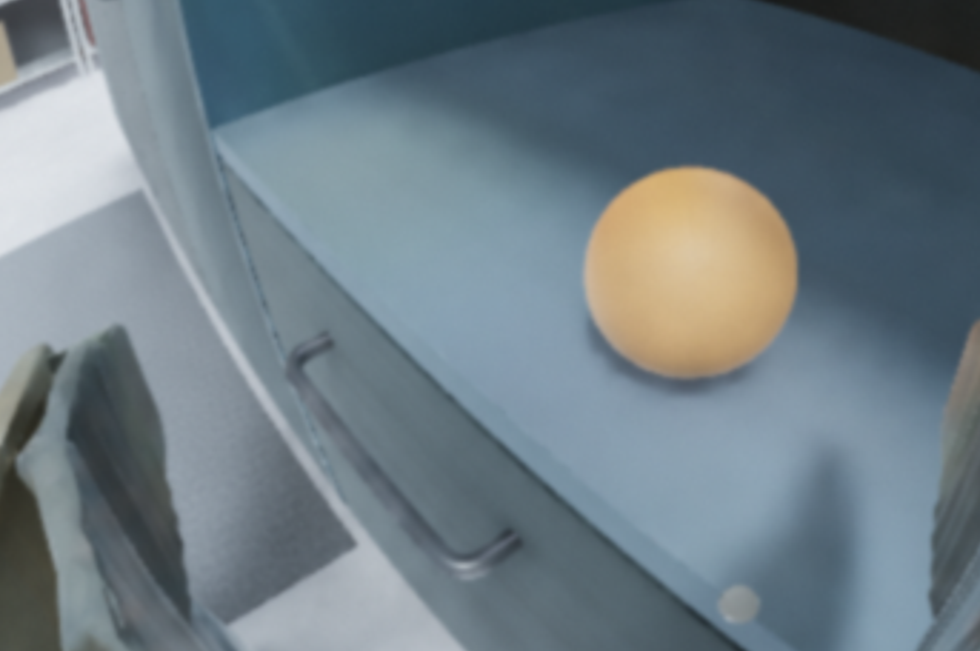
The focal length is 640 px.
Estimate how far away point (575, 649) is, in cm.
26.0
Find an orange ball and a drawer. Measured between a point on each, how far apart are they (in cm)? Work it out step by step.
Orange ball: at (724, 286), depth ≈ 16.7 cm
Drawer: at (410, 461), depth ≈ 32.0 cm
Gap across the image ≈ 15.1 cm
Depth gap = 32.0 − 16.7 = 15.3 cm
Total distance = √(gap across the image² + depth gap²) = √(15.1² + 15.3²) = 21.5 cm
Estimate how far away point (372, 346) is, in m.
0.28
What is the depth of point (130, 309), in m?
1.07
